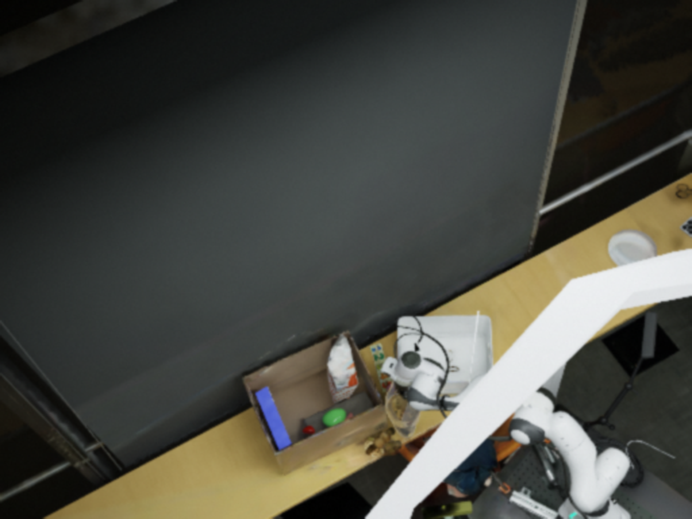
From this vantage point, how far off is the blue package located at 281,441 in centimeters? Answer: 354 cm
How far off is point 308,376 from whoever took this picture in centimeters? Answer: 391 cm
If you measured straight from the blue package located at 281,441 to point 373,402 with a ruler, what would you get in centimeters? Answer: 47 cm
What's the depth of point 566,369 in this frame in centimeters? Answer: 465 cm
the camera and point 220,376 less than 200 cm apart? (yes/no) Answer: no
Distance from camera to point 252,457: does it exceed 270 cm? (yes/no) Answer: yes
Need depth of point 212,462 from the camera. Report lengths in centimeters. Answer: 376 cm
